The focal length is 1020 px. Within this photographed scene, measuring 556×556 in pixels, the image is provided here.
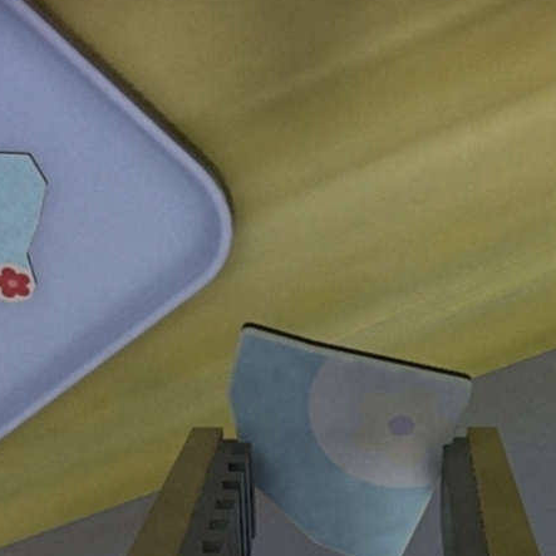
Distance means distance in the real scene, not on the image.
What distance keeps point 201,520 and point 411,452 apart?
0.027 m

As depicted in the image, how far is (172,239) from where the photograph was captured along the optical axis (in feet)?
1.126

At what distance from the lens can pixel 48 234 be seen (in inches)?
13.63

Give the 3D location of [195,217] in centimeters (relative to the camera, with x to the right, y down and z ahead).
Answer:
(-2.7, -2.0, 33.7)

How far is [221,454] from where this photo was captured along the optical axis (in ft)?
0.376

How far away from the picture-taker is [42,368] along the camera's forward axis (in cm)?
37.8

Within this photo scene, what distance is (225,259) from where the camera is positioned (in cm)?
33.5

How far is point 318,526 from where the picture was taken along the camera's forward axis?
123 mm

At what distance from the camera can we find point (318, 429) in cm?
11.6

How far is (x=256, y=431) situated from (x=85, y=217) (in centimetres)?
23.6

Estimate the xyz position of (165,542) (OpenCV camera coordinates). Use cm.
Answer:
(-1.1, 2.5, 9.7)

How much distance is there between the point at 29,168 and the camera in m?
0.330

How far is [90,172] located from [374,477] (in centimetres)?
23.1

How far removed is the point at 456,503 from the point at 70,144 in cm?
24.7

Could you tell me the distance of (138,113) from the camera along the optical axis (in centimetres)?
30.7

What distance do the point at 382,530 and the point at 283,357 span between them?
0.028 meters

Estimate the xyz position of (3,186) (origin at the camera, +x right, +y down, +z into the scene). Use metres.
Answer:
(-0.087, -0.029, 0.334)
